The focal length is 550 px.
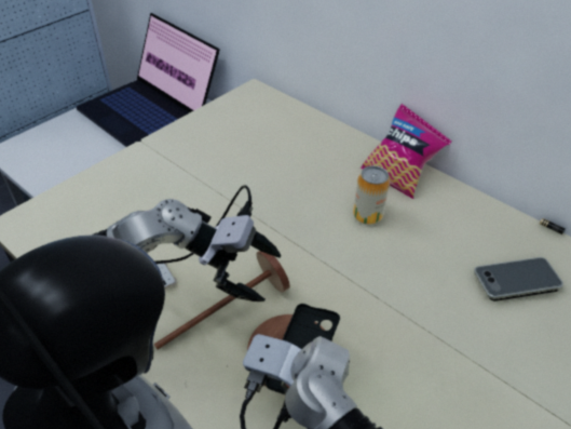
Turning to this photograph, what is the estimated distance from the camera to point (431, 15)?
1.102m

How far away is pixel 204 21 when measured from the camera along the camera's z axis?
159.0 centimetres

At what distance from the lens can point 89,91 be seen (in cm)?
176.7

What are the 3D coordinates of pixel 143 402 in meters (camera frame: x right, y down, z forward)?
(-0.142, 0.187, 0.538)

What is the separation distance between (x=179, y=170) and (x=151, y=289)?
86.5 centimetres

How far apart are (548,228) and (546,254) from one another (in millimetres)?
79

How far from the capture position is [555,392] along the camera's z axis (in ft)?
2.887

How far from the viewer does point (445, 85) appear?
1161 mm

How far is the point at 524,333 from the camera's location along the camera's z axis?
96.1 centimetres

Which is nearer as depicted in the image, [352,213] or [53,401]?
[53,401]

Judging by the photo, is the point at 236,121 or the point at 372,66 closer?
the point at 372,66

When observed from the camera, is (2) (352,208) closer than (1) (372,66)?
Yes

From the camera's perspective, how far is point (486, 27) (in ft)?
3.408

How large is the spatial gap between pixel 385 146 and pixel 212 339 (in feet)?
1.881

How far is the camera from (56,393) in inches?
18.15

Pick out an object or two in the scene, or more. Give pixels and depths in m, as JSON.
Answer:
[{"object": "wooden stand", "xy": [276, 279], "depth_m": 0.976}, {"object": "grey phone", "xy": [494, 279], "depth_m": 1.023}]

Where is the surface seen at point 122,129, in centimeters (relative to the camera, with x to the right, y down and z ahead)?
(-47.6, -24.9, 160.4)

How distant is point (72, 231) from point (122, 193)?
141 mm
